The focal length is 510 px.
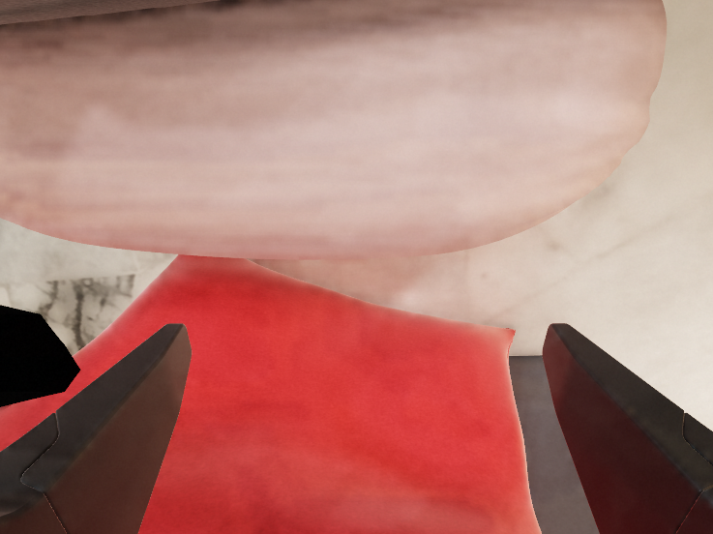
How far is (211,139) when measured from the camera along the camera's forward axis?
254 mm

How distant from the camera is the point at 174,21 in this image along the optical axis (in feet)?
0.82

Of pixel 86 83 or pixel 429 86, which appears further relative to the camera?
pixel 86 83

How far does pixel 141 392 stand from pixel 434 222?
185 millimetres

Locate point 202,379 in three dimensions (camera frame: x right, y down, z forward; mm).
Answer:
(-116, 85, 387)

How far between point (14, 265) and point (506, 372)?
64.5 cm

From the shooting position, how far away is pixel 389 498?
288mm

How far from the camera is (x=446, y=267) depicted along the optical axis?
1.970ft

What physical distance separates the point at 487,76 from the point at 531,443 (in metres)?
0.39

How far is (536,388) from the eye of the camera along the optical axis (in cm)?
57.3

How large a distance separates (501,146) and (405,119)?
4.5cm

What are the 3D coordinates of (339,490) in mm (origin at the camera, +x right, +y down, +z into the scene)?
(-9, 122, 282)

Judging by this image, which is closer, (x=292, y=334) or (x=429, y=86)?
(x=429, y=86)

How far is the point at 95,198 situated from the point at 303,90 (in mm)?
128

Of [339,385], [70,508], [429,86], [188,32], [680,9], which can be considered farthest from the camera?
[680,9]

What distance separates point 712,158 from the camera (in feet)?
1.67

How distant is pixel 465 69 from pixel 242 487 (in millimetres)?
229

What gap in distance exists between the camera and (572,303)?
59.5 cm

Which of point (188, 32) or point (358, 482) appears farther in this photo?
point (358, 482)

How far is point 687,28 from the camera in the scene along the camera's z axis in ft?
1.53

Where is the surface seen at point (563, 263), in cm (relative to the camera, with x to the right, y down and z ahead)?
(23.3, -0.4, 57.7)

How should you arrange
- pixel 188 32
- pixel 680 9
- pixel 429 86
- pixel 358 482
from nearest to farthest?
pixel 429 86
pixel 188 32
pixel 358 482
pixel 680 9

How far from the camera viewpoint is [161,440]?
0.11 metres
